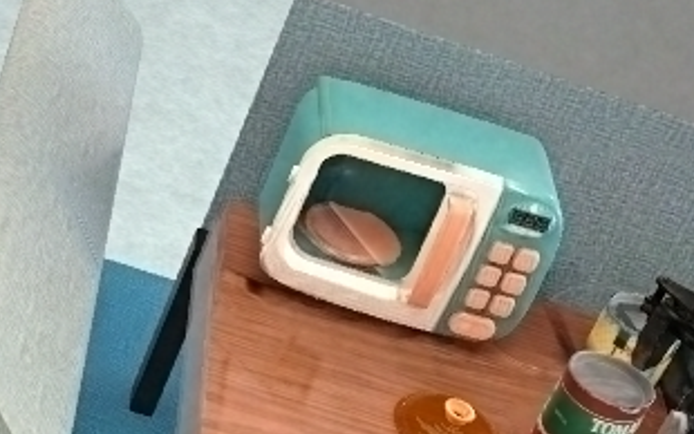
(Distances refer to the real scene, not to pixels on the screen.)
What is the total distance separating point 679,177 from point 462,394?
10.87 inches

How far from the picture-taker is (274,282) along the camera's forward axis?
1591 millimetres

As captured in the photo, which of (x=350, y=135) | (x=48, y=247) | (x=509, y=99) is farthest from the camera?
(x=509, y=99)

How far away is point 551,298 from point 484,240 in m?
0.203

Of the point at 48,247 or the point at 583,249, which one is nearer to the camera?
the point at 48,247

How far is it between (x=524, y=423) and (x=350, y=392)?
0.147 meters

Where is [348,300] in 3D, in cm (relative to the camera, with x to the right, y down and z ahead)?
(0.1, 6.6, 157.5)

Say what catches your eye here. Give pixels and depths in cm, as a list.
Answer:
- turquoise toy microwave (415, 189): 153.5 cm

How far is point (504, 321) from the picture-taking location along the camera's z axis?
5.235 ft

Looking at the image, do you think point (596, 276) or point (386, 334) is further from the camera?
point (596, 276)

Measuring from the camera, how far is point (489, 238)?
5.091 feet

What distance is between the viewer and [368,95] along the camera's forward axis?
156.8 cm

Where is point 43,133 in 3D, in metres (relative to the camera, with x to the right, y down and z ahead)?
(-0.218, -0.060, 1.442)

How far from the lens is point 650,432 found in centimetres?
161.5

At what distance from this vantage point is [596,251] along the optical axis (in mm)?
1711

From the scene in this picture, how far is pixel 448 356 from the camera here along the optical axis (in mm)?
1597

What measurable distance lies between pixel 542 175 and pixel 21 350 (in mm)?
489

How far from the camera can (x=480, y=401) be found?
5.123 ft
